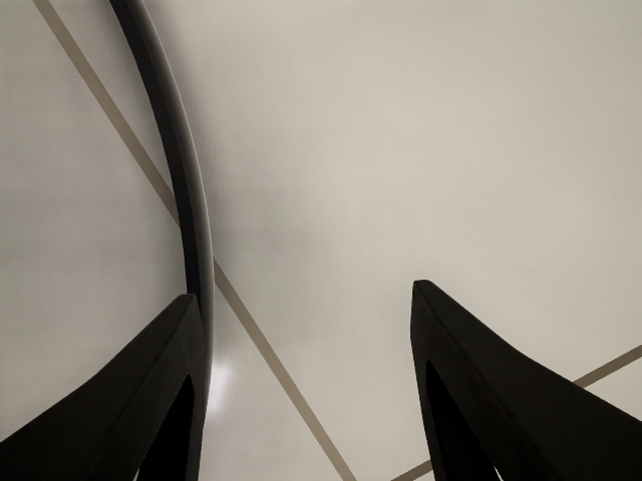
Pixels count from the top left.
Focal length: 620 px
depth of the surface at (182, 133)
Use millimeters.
About 134 millimeters
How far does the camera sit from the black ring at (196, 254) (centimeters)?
About 13.7 centimeters
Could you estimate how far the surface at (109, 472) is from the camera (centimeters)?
About 6.6 centimeters
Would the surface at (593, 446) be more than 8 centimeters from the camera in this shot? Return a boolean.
False
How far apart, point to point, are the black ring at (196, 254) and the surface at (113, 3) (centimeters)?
About 5.4 centimeters
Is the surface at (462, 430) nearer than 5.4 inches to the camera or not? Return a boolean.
True
